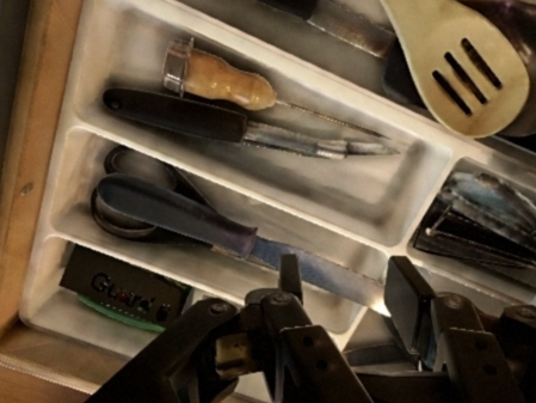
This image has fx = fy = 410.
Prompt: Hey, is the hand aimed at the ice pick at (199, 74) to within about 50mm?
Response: no

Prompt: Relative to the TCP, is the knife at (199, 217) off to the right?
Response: no

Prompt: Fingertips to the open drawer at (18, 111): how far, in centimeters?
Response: approximately 22.8cm

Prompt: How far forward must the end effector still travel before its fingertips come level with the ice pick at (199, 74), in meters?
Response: approximately 0.167m

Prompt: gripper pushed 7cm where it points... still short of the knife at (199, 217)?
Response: yes

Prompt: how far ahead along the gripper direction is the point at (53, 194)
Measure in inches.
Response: approximately 6.2in

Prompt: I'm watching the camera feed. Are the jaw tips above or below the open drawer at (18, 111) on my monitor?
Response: below

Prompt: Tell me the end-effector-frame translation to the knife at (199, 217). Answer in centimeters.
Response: 8.6cm left; 2.4cm down; 16.2cm forward

